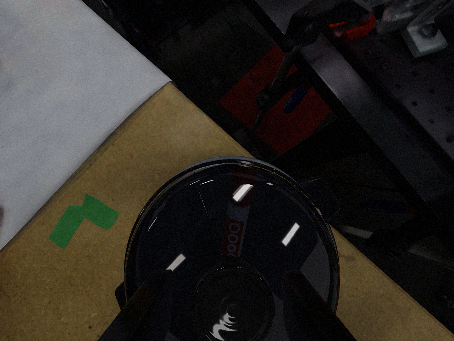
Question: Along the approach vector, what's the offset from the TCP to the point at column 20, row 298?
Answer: 8.8cm

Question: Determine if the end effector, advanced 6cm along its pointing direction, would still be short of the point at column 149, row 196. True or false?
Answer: true

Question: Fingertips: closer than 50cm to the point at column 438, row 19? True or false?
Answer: true

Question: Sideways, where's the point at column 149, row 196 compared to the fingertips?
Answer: left by 8.4cm

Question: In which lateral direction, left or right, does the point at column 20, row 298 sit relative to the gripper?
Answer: left

